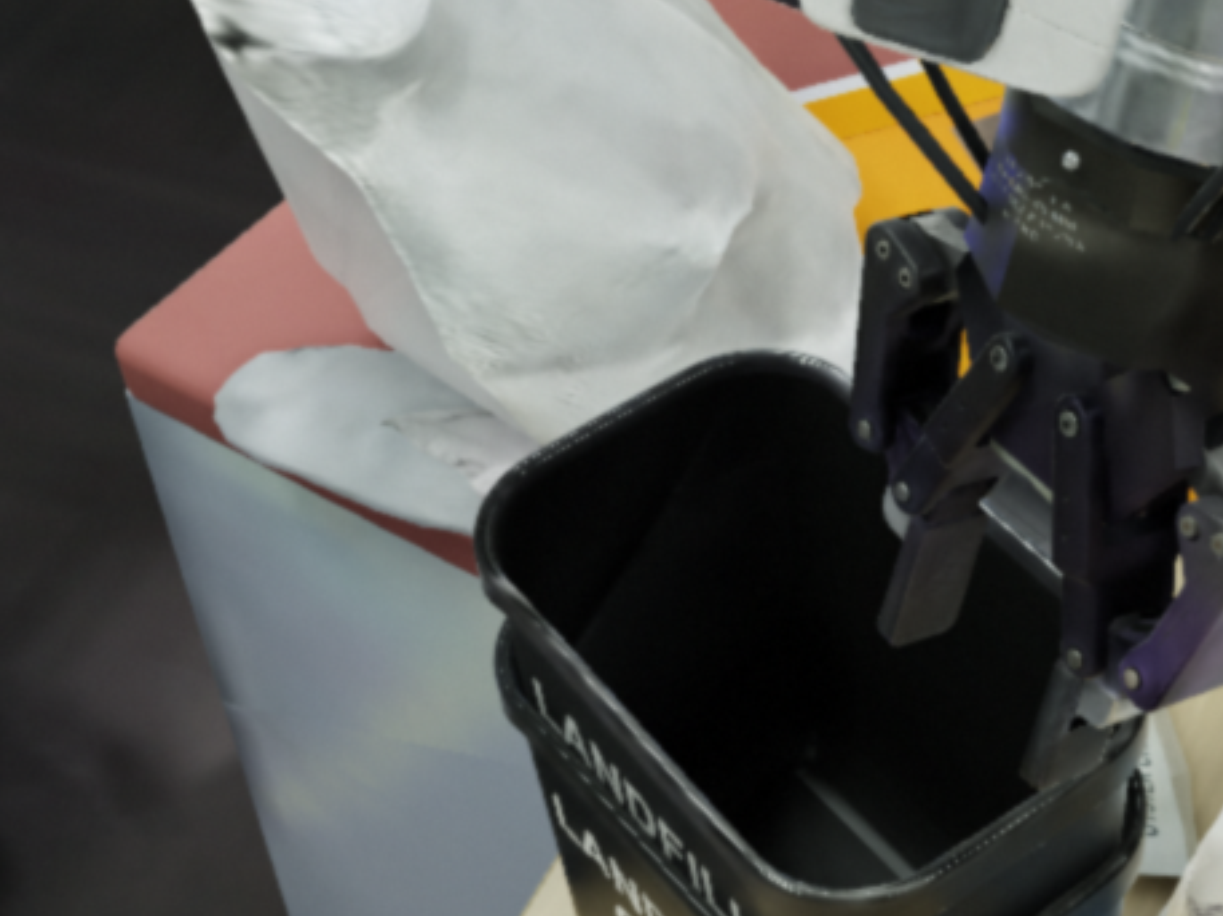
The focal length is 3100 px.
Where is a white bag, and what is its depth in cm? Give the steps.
Position in the image: (557, 68)
Endpoints: (281, 187), (829, 129)
Size in the image = √((829 − 281)² + (187 − 129)²) = 551 px
Real size ≈ 24.6 cm
Depth = focal length × real size / size in the image = 3100 × 24.6 / 551 = 138.4 cm
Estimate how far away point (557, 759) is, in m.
0.88
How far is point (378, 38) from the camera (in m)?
1.24
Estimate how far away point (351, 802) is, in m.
1.70
